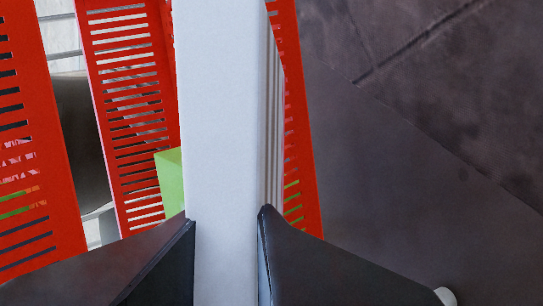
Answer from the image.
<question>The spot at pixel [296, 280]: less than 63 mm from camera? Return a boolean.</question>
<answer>False</answer>
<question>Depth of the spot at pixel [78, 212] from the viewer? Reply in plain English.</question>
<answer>The spot at pixel [78, 212] has a depth from the camera of 304 mm.</answer>
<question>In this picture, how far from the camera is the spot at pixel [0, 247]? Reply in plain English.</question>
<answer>Along the camera's viewing axis, the spot at pixel [0, 247] is 277 mm out.</answer>
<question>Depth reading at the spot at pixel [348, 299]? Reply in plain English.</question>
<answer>The distance between the lens and the spot at pixel [348, 299] is 76 mm.</answer>
